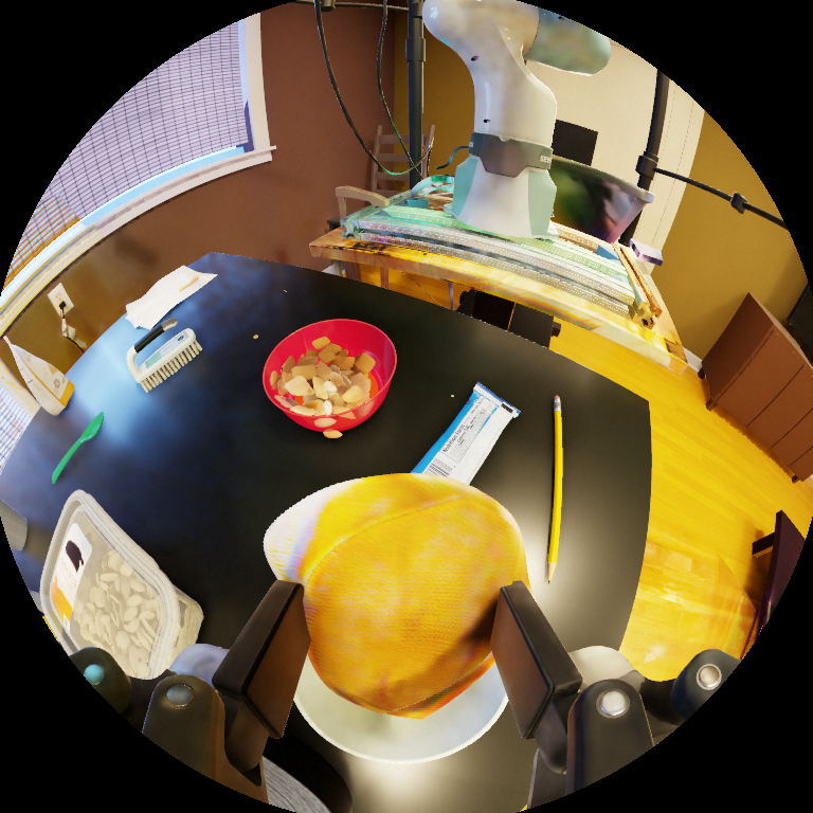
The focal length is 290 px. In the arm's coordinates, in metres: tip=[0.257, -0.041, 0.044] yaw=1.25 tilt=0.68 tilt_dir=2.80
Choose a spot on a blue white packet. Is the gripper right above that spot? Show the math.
Blue white packet: pixel (459, 452)
Spot straight below the gripper: (400, 599)
Error right in the image ≈ 0.047 m
Error up in the image ≈ 0.110 m
Image right, in the arm's axes = (cos(yaw), sin(yaw)) = (cos(1.25), sin(1.25)) = (0.315, 0.949)
Image up, in the arm's axes = (-sin(yaw), cos(yaw)) = (-0.949, 0.315)
Move = error right * image right + error up * image up = 0.047 * (0.315, 0.949) + 0.110 * (-0.949, 0.315) = (-0.090, 0.079) m
Goal = tip + move = (0.257, -0.041) + (-0.090, 0.079) = (0.167, 0.038) m
Length of the move = sqrt((-0.090)^2 + 0.079^2) = 0.120 m
Lined up (within 0.02 m)? 0.120 >= 0.02, so no
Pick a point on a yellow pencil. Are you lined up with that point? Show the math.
Yellow pencil: pixel (557, 484)
Spot straight below the gripper: (400, 599)
Error right in the image ≈ 0.132 m
Error up in the image ≈ 0.082 m
Image right, in the arm's axes = (cos(yaw), sin(yaw)) = (cos(1.25), sin(1.25)) = (0.315, 0.949)
Image up, in the arm's axes = (-sin(yaw), cos(yaw)) = (-0.949, 0.315)
Move = error right * image right + error up * image up = 0.132 * (0.315, 0.949) + 0.082 * (-0.949, 0.315) = (-0.036, 0.151) m
Goal = tip + move = (0.257, -0.041) + (-0.036, 0.151) = (0.221, 0.110) m
Length of the move = sqrt((-0.036)^2 + 0.151^2) = 0.155 m
Lined up (within 0.02 m)? 0.155 >= 0.02, so no
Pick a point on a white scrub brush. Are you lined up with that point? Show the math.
White scrub brush: pixel (170, 353)
Spot straight below the gripper: (400, 599)
Error right in the image ≈ -0.297 m
Error up in the image ≈ 0.226 m
Image right, in the arm's axes = (cos(yaw), sin(yaw)) = (cos(1.25), sin(1.25)) = (0.315, 0.949)
Image up, in the arm's axes = (-sin(yaw), cos(yaw)) = (-0.949, 0.315)
Move = error right * image right + error up * image up = -0.297 * (0.315, 0.949) + 0.226 * (-0.949, 0.315) = (-0.308, -0.211) m
Goal = tip + move = (0.257, -0.041) + (-0.308, -0.211) = (-0.051, -0.252) m
Length of the move = sqrt((-0.308)^2 + (-0.211)^2) = 0.373 m
Lined up (within 0.02 m)? 0.373 >= 0.02, so no
